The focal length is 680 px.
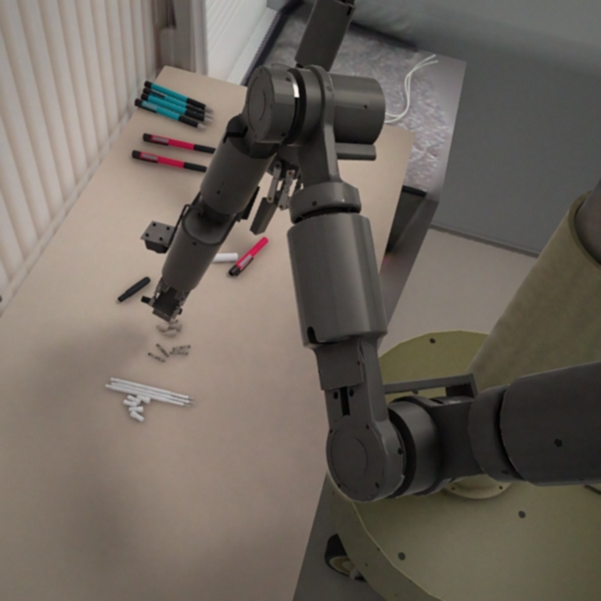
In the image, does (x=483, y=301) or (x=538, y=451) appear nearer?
(x=538, y=451)

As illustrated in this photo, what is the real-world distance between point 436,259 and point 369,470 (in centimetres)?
158.2

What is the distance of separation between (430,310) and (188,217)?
1.354 m

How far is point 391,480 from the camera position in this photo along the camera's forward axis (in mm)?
475

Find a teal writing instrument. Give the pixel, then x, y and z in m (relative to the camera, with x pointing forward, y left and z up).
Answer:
[178,102], at (1.129, 0.203, 0.329)

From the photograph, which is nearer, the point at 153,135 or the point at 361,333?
the point at 361,333

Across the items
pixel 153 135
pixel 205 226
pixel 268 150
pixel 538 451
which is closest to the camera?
pixel 538 451

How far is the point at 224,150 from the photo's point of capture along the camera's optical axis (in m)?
0.560

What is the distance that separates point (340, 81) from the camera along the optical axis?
1.745 ft

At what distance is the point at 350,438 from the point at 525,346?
469 mm

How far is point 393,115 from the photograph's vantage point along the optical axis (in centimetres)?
144.2

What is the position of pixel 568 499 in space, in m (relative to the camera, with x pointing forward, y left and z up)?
(1.227, -0.486, -0.361)

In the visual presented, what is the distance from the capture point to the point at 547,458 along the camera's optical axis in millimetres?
408

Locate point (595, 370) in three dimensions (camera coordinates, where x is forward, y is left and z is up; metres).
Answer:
(0.399, -0.174, -0.041)

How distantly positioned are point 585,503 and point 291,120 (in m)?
1.017

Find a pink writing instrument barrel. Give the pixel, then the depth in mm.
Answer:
(235, 271), 938 mm

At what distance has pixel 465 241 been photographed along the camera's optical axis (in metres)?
2.062

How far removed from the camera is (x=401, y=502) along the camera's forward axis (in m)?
1.185

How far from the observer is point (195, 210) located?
0.630 m
